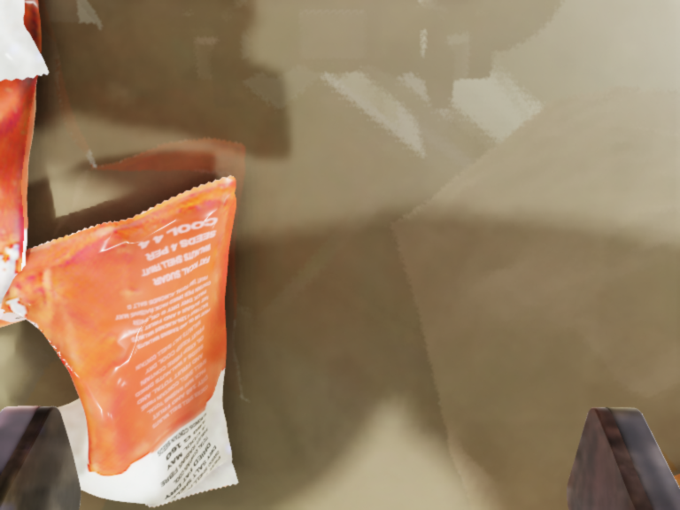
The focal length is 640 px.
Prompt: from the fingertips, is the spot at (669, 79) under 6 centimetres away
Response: No

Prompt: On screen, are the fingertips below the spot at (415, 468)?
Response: No

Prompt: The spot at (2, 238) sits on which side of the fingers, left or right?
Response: left

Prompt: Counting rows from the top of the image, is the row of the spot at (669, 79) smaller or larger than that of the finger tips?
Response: Smaller

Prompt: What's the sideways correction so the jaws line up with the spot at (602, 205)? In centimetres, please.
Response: right: 7.3

